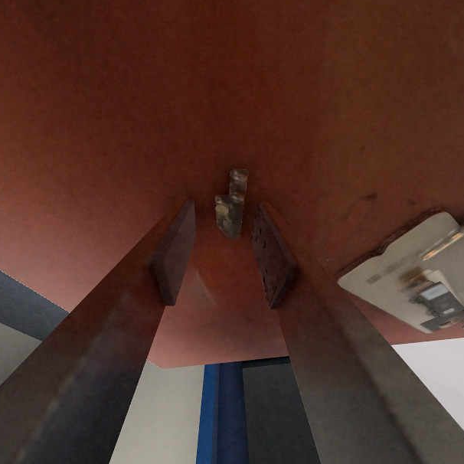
- pixel column 266, row 317 side relative to gripper (left/right): Right
- pixel column 151, row 90 left/right from fingers: 2.9 cm to the left
- measured fingertip distance to pixel column 314, row 1: 8.0 cm
- fingertip plane to pixel column 151, row 90: 1.2 cm
- pixel column 266, row 317 forward offset from fingertips along the gripper's axis: 1.1 cm
